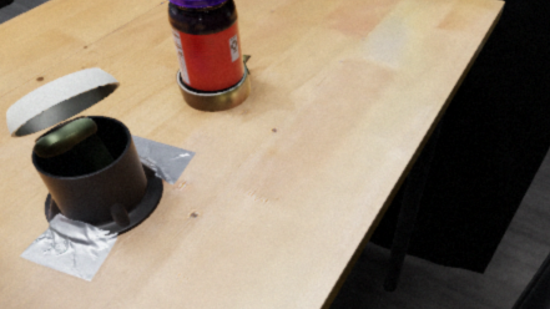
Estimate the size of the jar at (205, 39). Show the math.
Physical size ≈ 9.6 cm
Edges: (202, 7), (212, 93)
Apparent size = sqrt((212 - 202)^2 + (93 - 7)^2) = 87 px
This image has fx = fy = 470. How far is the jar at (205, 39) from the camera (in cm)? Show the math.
Distance = focal length * physical size / apparent size = 470 * 9.6 / 87 = 51.9 cm
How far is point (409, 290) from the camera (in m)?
1.362
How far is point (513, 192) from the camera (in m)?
1.133
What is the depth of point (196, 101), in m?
0.528
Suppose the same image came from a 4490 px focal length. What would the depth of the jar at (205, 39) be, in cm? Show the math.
Distance = focal length * physical size / apparent size = 4490 * 9.6 / 87 = 495.4 cm
